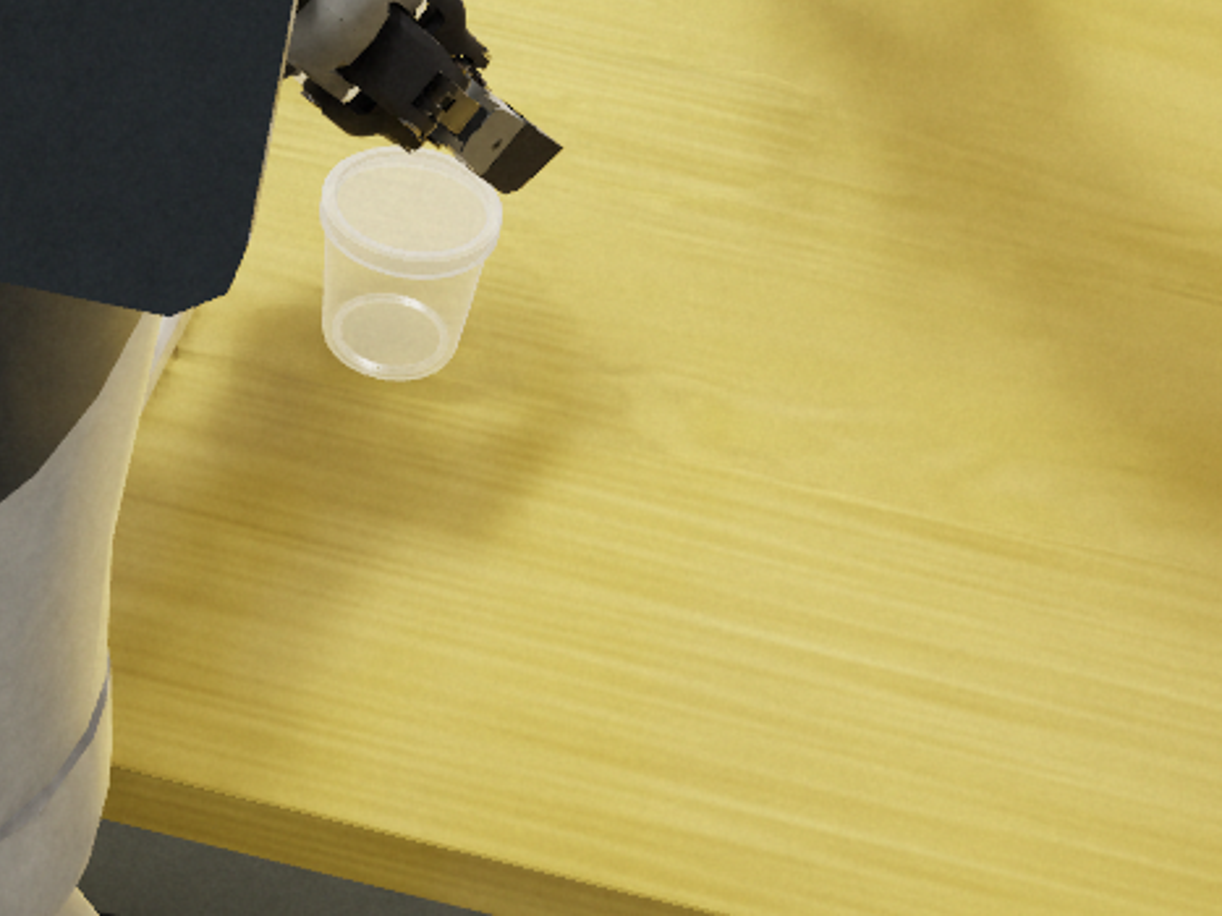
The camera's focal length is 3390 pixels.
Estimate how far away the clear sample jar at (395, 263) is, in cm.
108.1
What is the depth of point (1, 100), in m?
0.432
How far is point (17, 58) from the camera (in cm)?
43.0
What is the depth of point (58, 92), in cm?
43.1
